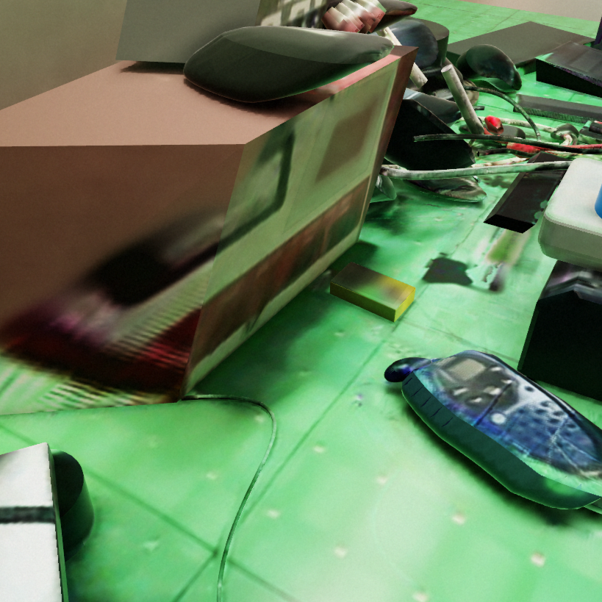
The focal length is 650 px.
I want to know how far the black calculator at (582, 76) is from the camera. Round it.
Answer:
Approximately 81 cm.
Could you estimate how far point (158, 92) is from the camera? Round it.
Answer:
I'd estimate 38 cm.
How far from the blue handheld radio at (525, 421) is point (119, 195)? Round it.
Answer:
About 24 cm apart.
For this image, determine the depth of the blue handheld radio at (525, 421). Round it.
Answer:
About 34 cm from the camera.
Does the gap between the lens and the grey box at (186, 6) exceed 70 cm?
Answer:
no
I'd like the distance from the camera to point (21, 455). Round it.
Answer:
Approximately 30 cm.
Taking depth into account, what's the distance between the black calculator at (582, 76) and point (238, 0)? Round it.
Answer:
About 58 cm, straight-line.
